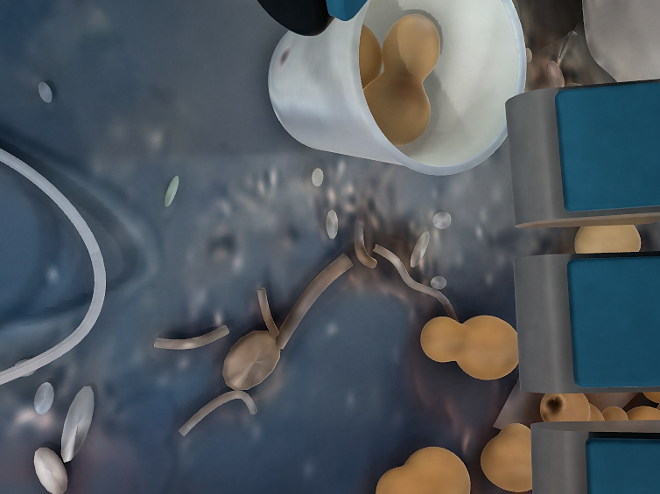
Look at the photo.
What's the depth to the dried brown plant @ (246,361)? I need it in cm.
The dried brown plant @ (246,361) sits about 27.8 centimeters away.

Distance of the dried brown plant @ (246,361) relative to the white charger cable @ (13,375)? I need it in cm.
The distance is about 8.9 centimeters.

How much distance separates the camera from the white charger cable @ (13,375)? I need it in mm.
Roughly 218 millimeters.

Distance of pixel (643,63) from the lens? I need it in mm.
Maybe 352 millimeters.

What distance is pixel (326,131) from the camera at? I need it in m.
About 0.247 meters from the camera.

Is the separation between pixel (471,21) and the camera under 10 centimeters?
No

